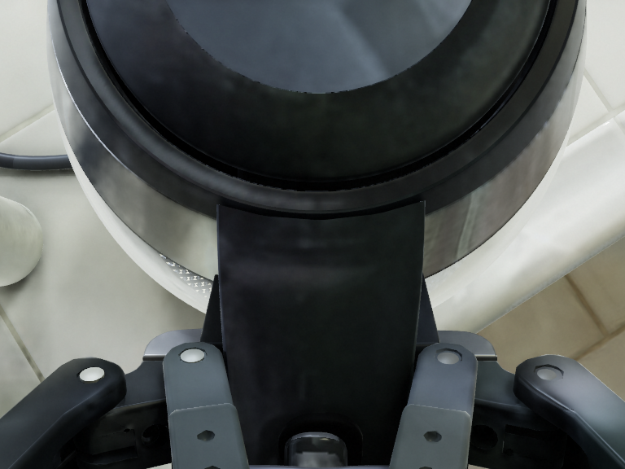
Tell me the distance between the camera and the point at (605, 364).
A. 135 centimeters B. 225 centimeters
Answer:
A. 135 centimeters
How distant is the black power cord near (63, 163) from the point at (605, 364)?
A. 187 centimeters B. 67 centimeters C. 112 centimeters
Answer:
C. 112 centimeters
What's the camera-distance offset of the black power cord near (63, 163) beyond the point at (299, 338)?
A. 44 centimeters B. 25 centimeters C. 8 centimeters D. 15 centimeters
Answer:
B. 25 centimeters
